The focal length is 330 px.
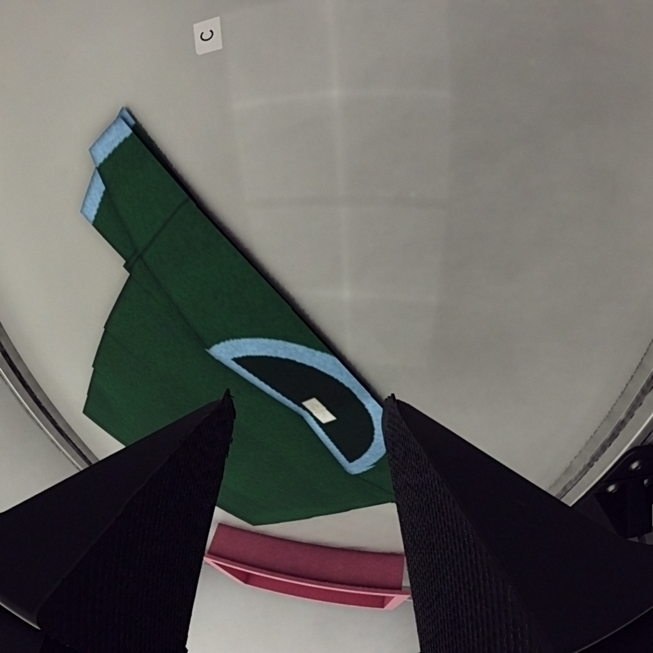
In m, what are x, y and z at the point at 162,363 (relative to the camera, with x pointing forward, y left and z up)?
(0.250, 0.134, -0.031)

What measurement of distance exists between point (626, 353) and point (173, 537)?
268 mm

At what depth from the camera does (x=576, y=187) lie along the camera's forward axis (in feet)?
0.400

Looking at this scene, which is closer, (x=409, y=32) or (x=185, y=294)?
(x=409, y=32)

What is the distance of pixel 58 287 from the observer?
232mm

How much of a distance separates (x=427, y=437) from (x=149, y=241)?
184mm

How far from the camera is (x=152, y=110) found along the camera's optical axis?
13.6cm

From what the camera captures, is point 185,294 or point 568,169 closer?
point 568,169

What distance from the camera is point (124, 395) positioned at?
0.298 meters

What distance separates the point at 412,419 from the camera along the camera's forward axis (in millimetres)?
74

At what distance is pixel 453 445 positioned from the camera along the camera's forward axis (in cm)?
6.0

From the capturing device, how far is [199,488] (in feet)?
0.214

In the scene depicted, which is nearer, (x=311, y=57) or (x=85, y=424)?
(x=311, y=57)

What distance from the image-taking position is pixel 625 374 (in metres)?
0.177

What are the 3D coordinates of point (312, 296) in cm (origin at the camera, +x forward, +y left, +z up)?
(19.1, 0.8, 1.7)

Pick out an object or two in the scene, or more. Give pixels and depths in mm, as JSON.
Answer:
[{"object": "tub", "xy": [261, 565], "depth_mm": 451}]

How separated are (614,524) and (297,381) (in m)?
0.292

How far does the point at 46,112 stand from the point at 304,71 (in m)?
0.185
